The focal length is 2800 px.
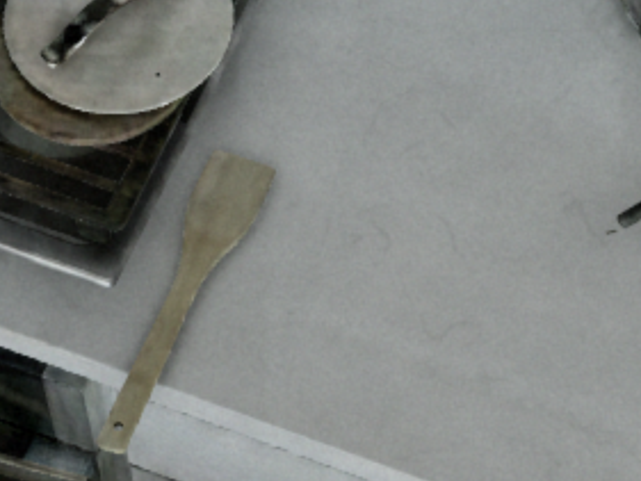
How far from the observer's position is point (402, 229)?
2.419 metres

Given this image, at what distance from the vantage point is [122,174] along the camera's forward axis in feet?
8.106

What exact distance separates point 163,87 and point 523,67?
0.329m

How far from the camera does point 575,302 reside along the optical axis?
2381 mm

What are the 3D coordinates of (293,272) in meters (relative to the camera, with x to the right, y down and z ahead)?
(-0.023, 0.027, 2.400)

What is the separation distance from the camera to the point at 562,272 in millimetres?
2395

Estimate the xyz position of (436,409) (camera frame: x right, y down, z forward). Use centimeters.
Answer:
(9.7, 14.0, 233.5)

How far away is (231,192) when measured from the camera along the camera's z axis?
2433mm

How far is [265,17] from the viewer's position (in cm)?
252.7

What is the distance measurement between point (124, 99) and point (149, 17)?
0.288ft

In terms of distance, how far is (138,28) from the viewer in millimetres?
2443

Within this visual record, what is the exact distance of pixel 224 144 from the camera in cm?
246.3

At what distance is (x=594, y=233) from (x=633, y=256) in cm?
3.9

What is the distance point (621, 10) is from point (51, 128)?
20.84 inches
